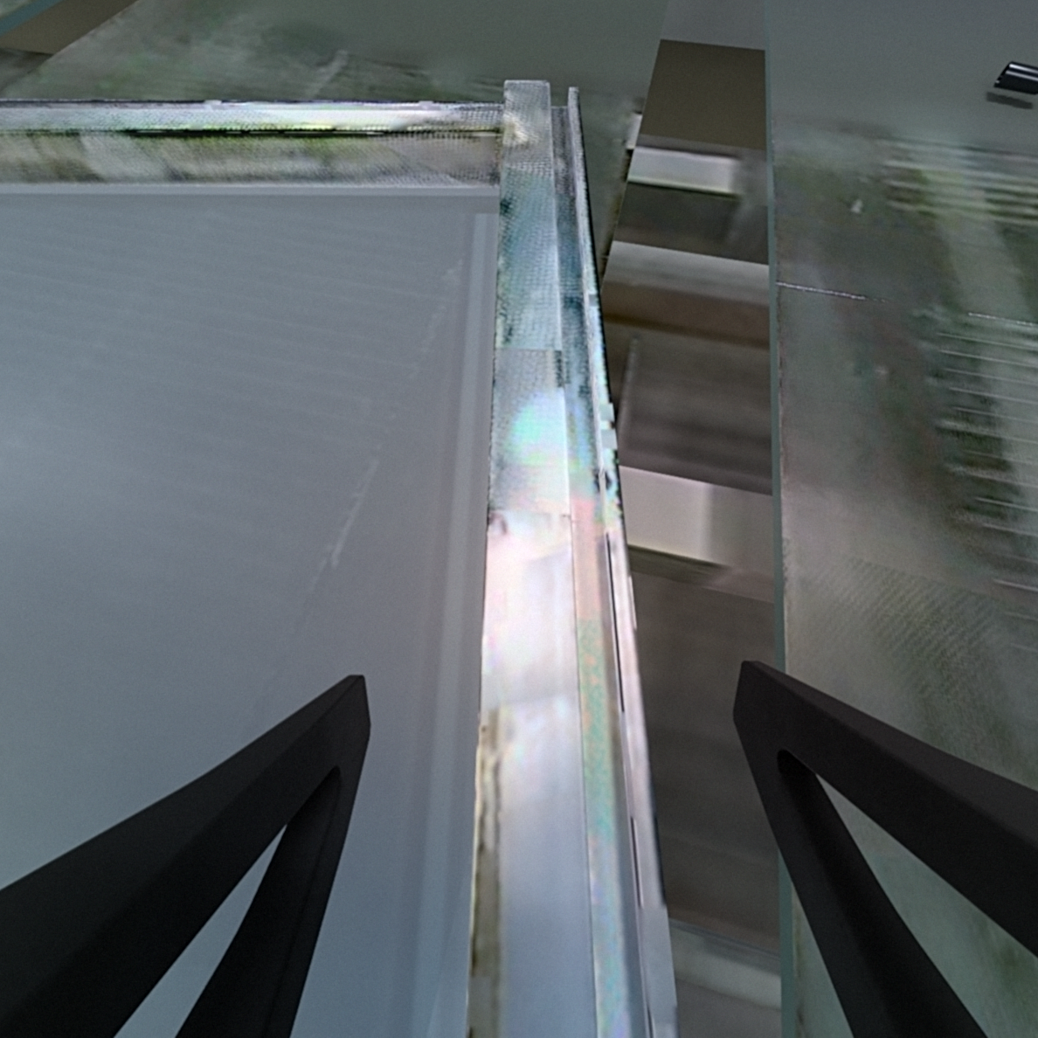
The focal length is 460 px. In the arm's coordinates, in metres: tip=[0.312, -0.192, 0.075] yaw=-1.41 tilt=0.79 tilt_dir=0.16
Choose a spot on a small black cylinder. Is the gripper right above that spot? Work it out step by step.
Small black cylinder: at (1021, 83)
Spot straight below the gripper: (546, 697)
Offset right in the image ≈ 0.295 m
Offset up in the image ≈ 0.332 m
Image right, in the arm's axes = (cos(yaw), sin(yaw)) = (cos(-1.41), sin(-1.41)) = (0.160, -0.987)
Image up, in the arm's axes = (-sin(yaw), cos(yaw)) = (0.987, 0.160)
Move = offset right · image right + offset up · image up = 0.295 · (0.160, -0.987) + 0.332 · (0.987, 0.160) = (0.375, -0.238) m
Goal = tip + move = (0.312, -0.192) + (0.375, -0.238) = (0.687, -0.430) m
Length of the move = √(0.375² + (-0.238)²) = 0.444 m
Lined up (within 0.02 m)? 0.444 ≥ 0.02, so no
